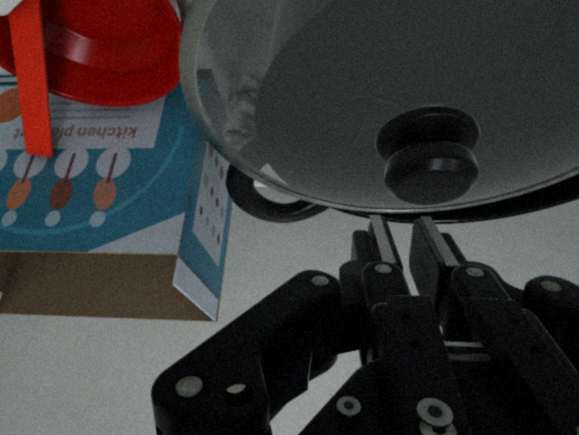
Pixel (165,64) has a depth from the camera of 13 in.
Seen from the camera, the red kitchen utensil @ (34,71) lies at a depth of 12 in.
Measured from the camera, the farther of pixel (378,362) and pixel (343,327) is pixel (343,327).
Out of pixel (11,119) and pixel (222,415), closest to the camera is pixel (222,415).
